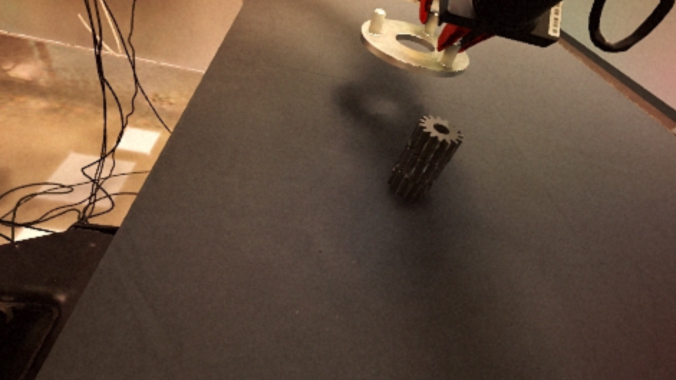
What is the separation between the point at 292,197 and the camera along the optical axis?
0.29 meters

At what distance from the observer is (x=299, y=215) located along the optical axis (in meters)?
0.28

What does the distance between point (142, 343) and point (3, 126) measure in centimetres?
181.6

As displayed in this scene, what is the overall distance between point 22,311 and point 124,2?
1.01m

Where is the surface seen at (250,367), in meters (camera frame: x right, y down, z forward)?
(-0.053, 0.106, 0.193)

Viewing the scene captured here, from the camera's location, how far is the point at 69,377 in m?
0.17

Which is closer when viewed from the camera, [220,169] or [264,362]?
[264,362]

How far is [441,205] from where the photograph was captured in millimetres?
340

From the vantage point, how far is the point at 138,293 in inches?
8.05

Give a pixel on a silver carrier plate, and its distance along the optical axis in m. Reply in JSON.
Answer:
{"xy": [448, 62], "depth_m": 0.362}

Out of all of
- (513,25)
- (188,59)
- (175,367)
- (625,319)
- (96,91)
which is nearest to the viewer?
(175,367)

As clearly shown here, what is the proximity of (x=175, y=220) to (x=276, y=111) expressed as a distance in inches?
7.36

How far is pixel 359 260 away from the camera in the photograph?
266 mm

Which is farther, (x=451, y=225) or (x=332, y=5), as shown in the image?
(x=332, y=5)

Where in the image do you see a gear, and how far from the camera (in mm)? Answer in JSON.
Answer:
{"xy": [441, 135], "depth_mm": 286}

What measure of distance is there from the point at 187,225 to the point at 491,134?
428 millimetres

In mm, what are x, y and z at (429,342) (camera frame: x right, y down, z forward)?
(65, 109, 234)

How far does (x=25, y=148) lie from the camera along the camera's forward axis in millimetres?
1312

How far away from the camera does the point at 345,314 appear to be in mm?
231
